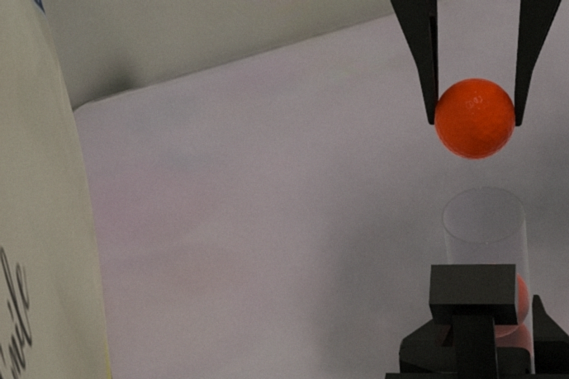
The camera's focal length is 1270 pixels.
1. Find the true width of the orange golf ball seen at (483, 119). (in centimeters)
4.2 cm
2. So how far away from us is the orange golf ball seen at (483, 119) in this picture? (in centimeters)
65.7 cm
